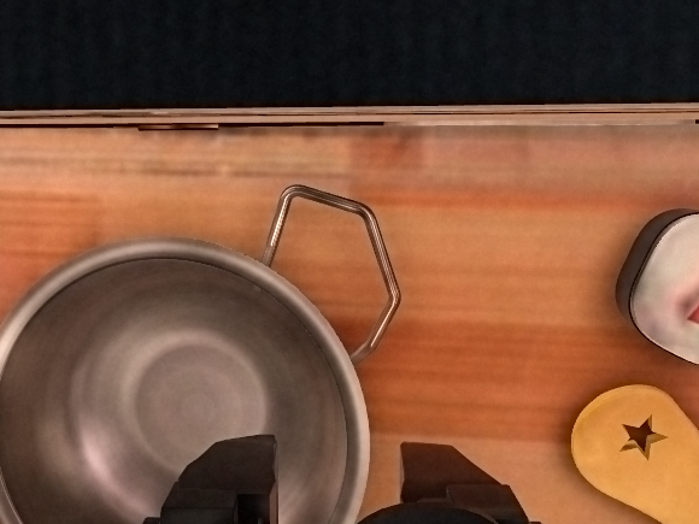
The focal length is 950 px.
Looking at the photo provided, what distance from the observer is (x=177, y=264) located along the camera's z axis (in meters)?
0.23

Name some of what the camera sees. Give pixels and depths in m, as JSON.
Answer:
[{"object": "silver pot", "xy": [111, 423], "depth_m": 0.251}, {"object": "yellow brush", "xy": [682, 466], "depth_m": 0.231}]

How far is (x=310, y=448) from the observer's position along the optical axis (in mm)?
242

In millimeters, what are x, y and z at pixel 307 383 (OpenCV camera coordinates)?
(-11, 31, 241)

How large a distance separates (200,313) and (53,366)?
0.130 ft

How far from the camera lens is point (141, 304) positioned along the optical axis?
244mm

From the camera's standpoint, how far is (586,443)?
0.23 m

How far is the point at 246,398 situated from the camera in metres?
0.25

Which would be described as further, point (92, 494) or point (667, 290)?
point (92, 494)

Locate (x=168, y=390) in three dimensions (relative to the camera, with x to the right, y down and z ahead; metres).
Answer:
(-0.048, 0.034, 0.249)

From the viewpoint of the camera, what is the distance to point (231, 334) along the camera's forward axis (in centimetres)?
24.5

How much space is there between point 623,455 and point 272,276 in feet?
0.31

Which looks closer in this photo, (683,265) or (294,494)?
(683,265)

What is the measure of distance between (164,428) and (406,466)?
95 mm

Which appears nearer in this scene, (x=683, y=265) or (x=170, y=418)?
(x=683, y=265)

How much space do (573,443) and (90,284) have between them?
123 millimetres

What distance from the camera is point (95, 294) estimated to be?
236 millimetres

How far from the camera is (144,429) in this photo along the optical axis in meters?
0.25
